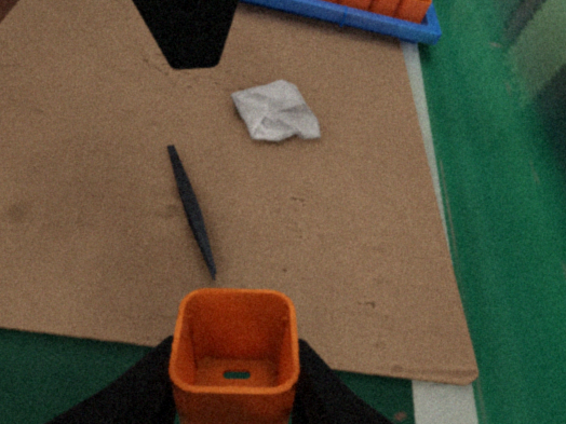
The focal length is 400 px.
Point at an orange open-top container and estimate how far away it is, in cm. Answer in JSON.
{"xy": [263, 333], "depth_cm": 12.6}
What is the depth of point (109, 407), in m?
0.07
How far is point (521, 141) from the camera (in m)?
0.41
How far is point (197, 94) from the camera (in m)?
0.34
